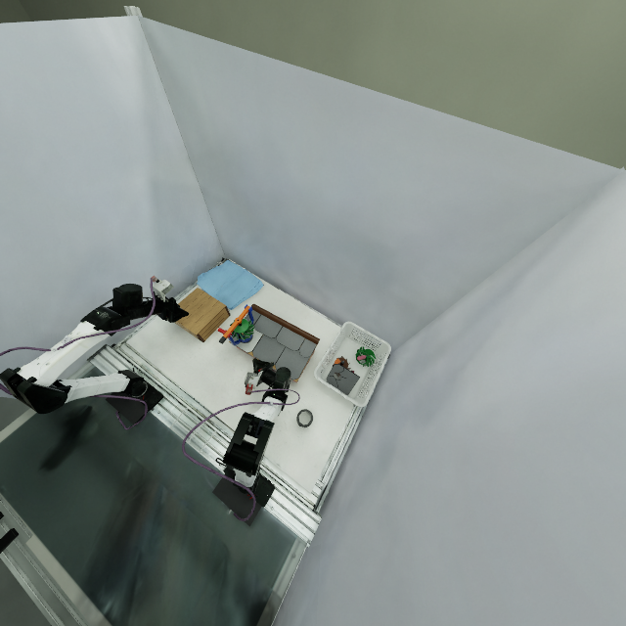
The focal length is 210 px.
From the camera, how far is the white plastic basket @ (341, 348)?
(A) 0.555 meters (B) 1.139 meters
(B) 1.139 meters
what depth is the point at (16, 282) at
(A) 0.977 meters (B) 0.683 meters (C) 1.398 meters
(B) 0.683 meters
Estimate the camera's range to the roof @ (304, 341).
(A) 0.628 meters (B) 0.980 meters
(B) 0.980 meters
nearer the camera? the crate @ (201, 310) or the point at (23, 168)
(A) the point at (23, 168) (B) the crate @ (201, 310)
(A) the point at (23, 168)
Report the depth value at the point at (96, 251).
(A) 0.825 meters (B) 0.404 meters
(A) 0.825 meters
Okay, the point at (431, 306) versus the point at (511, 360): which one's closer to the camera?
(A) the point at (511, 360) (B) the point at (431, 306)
(A) the point at (511, 360)
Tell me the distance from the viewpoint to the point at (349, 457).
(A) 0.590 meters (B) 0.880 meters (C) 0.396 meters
(B) 0.880 meters
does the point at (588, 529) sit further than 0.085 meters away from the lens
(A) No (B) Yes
(B) Yes
